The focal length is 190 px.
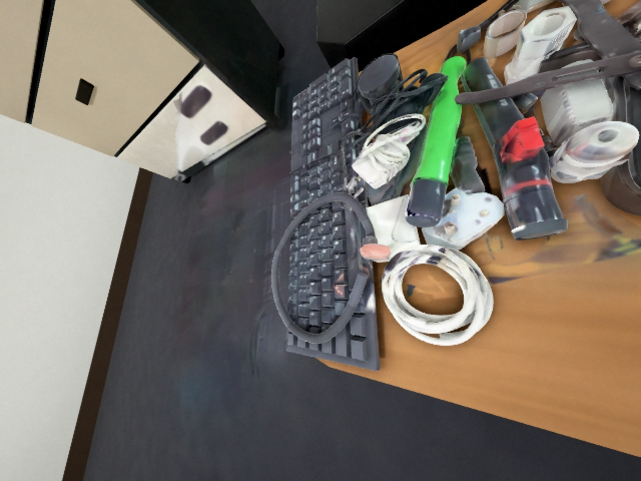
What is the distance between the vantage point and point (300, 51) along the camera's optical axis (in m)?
0.83

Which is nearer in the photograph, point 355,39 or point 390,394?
point 355,39

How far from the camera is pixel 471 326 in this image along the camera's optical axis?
0.508 ft

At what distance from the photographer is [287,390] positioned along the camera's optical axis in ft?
1.78

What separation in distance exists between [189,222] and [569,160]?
1.41 metres

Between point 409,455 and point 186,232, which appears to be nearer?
point 409,455

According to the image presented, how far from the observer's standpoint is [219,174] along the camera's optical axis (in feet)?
3.43

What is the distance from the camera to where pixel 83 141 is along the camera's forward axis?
88.7cm

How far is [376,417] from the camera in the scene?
40.8cm

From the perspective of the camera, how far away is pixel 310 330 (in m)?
0.24

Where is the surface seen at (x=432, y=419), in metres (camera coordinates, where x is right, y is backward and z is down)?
(0.212, -0.357, 0.339)

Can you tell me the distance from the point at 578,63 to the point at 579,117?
0.05 meters

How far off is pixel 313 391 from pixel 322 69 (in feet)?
3.57

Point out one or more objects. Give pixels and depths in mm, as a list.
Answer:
- riveted metal strips (605, 33): 144 mm
- white plastic fitting (587, 159): 126 mm
- green flashlight (439, 143): 183 mm
- black gas lighter (534, 182): 147 mm

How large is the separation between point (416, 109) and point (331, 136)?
11.9cm

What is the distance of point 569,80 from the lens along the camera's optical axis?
147 millimetres

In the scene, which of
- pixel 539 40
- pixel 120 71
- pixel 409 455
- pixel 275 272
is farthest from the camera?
pixel 120 71

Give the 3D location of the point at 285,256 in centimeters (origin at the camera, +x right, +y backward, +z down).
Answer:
(-11.9, -64.8, 5.4)
